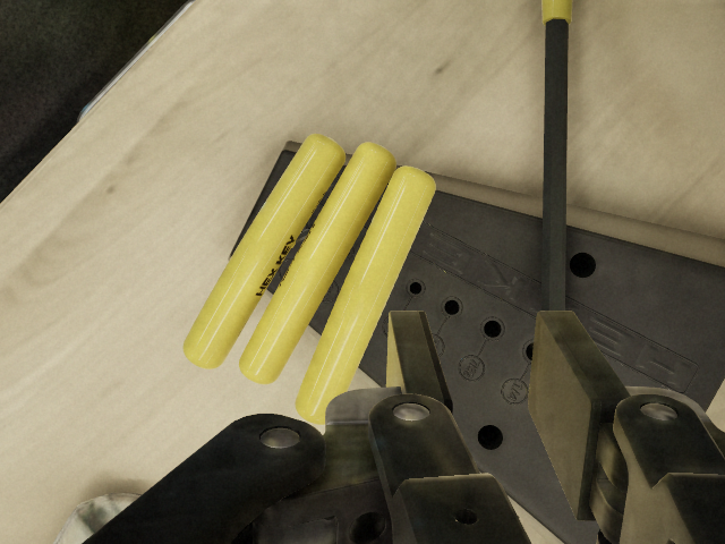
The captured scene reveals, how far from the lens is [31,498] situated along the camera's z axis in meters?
0.393

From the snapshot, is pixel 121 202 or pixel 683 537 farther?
pixel 121 202

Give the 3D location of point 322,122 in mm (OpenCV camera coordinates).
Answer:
(-17, -62, 376)

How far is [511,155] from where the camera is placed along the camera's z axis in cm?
37.6

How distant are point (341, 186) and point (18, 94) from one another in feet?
3.639

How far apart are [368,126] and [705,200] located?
0.145 meters

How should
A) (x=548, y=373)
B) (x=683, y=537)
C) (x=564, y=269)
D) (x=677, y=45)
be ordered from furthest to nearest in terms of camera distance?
(x=677, y=45)
(x=564, y=269)
(x=548, y=373)
(x=683, y=537)

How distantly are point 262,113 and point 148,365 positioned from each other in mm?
117

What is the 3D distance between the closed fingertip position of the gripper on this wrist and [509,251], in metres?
0.180

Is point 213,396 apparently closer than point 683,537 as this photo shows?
No

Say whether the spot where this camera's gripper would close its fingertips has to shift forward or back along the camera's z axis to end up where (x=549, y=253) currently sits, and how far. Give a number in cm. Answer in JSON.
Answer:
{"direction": "forward", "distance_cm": 16.2}

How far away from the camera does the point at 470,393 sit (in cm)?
35.2

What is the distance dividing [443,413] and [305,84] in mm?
269

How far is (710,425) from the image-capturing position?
0.135 meters

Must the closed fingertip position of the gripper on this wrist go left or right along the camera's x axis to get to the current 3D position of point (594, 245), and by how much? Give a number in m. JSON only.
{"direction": "right", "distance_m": 0.066}

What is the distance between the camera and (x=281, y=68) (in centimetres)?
37.4

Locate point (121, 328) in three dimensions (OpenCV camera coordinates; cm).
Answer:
(-10.2, 2.4, 38.5)

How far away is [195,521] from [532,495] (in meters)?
0.267

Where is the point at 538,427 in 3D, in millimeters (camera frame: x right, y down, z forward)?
(33, 29, 168)

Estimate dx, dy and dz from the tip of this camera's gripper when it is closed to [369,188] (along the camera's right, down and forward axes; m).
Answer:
(-0.020, -0.041, 0.089)

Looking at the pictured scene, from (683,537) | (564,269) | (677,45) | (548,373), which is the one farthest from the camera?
(677,45)

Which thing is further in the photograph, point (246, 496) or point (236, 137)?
point (236, 137)

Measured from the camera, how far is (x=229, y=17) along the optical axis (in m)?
0.372

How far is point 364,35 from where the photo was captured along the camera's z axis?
0.372 metres

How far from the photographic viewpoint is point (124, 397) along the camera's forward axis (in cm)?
38.8

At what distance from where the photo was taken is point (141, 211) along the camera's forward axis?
38.0 centimetres
